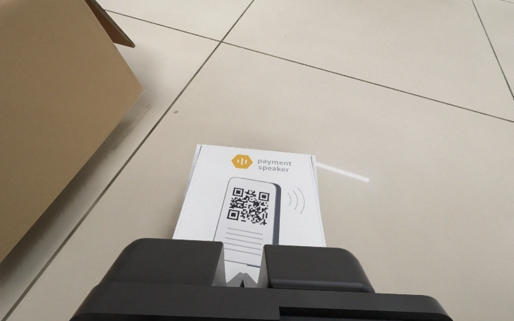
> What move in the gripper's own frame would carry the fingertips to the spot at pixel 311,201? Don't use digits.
right by six centimetres, then up by two centimetres, then forward by seven centimetres
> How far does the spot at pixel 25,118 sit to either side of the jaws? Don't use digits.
left by twenty-one centimetres
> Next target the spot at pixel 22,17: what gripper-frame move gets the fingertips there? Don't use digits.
left by twenty centimetres, then up by seventeen centimetres, then forward by thirteen centimetres
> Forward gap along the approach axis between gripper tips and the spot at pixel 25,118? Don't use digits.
eleven centimetres
